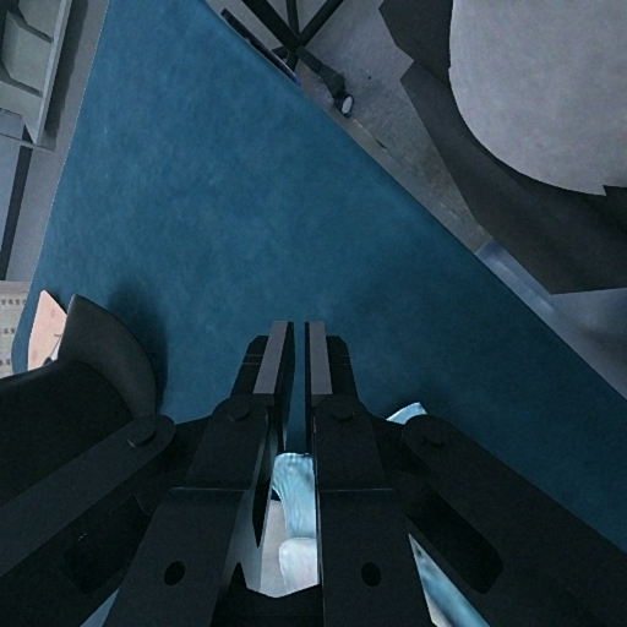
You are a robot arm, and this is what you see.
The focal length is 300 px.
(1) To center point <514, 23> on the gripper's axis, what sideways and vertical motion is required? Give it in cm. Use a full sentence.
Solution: In the wrist camera view, aligning the jaws with point <514, 23> takes a move of 5.3 centimeters right and 8.8 centimeters up.
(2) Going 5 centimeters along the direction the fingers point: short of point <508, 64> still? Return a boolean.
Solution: False
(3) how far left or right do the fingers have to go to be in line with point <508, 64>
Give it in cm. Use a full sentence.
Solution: The sideways correction needed to align the end effector with point <508, 64> is 5.8 centimeters right.
